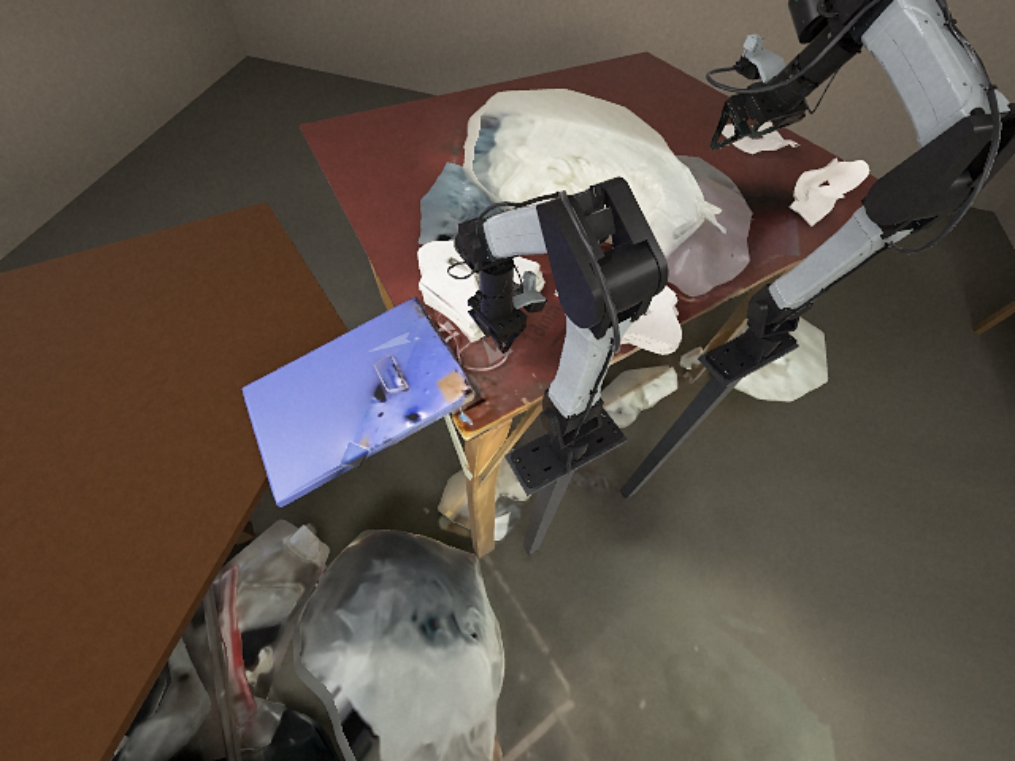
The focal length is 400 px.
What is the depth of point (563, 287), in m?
0.398
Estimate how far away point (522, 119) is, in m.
1.048
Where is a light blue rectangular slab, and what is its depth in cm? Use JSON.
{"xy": [352, 393], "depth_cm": 75.0}
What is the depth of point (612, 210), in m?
0.405
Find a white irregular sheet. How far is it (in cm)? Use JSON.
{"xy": [842, 179], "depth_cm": 112.6}
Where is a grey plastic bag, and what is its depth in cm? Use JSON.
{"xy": [441, 647], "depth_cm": 104.0}
